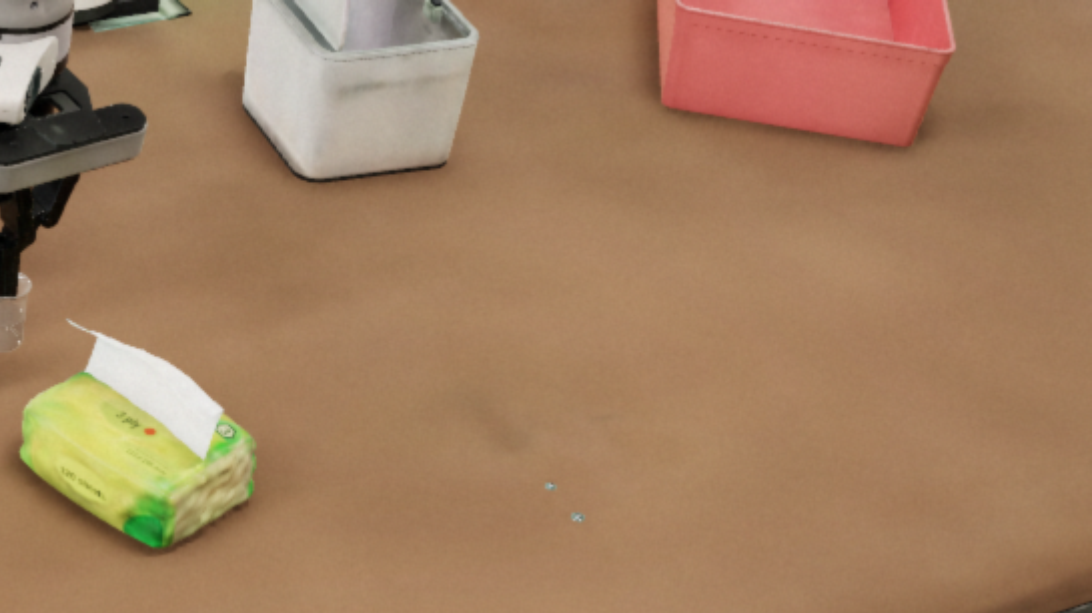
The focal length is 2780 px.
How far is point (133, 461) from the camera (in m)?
1.81
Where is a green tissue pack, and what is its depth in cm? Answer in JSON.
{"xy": [97, 431], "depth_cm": 183.3}
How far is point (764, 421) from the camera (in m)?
2.06
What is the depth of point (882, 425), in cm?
207.4
